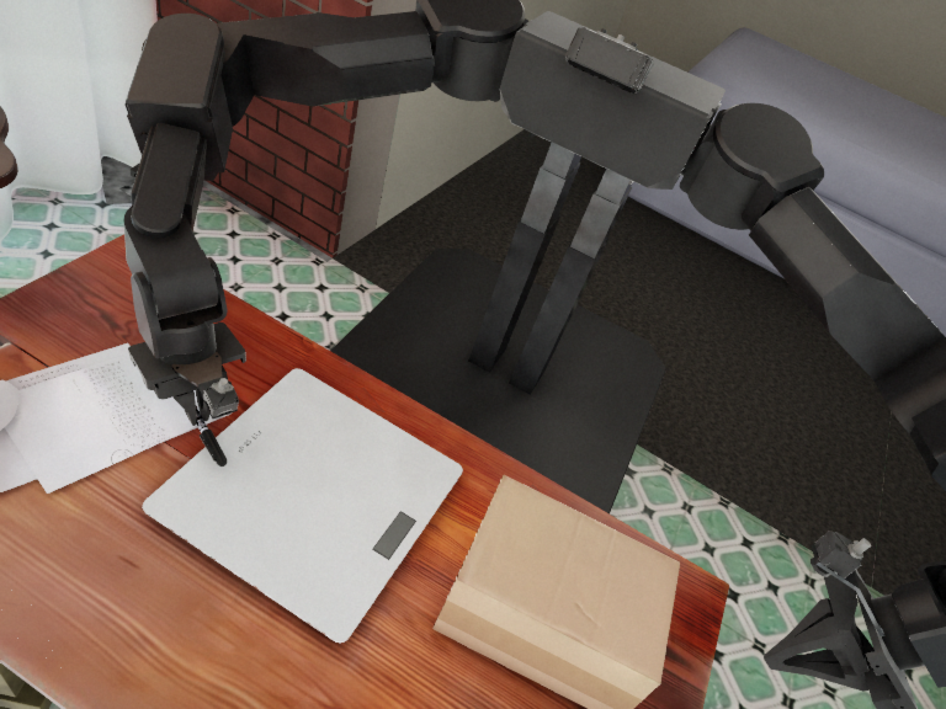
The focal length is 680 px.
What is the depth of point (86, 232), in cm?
170.4
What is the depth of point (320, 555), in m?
0.730
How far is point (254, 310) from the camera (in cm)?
97.8
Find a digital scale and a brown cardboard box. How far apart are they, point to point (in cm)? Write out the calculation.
Digital scale: at (334, 499), depth ≈ 78.1 cm
Brown cardboard box: at (535, 553), depth ≈ 68.6 cm
Offset across the image ≈ 22.5 cm
Depth offset = 78.1 - 68.6 = 9.5 cm
Straight-line distance = √(offset across the image² + depth offset²) = √(22.5² + 9.5²) = 24.4 cm
